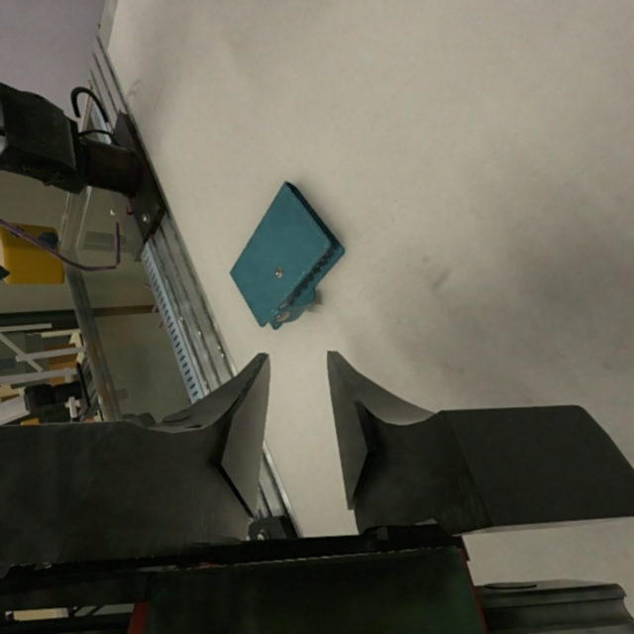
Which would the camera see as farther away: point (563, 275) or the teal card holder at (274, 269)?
the teal card holder at (274, 269)
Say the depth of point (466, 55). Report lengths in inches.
6.1 inches
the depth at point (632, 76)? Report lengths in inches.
4.7 inches
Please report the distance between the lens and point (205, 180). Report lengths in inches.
12.7 inches
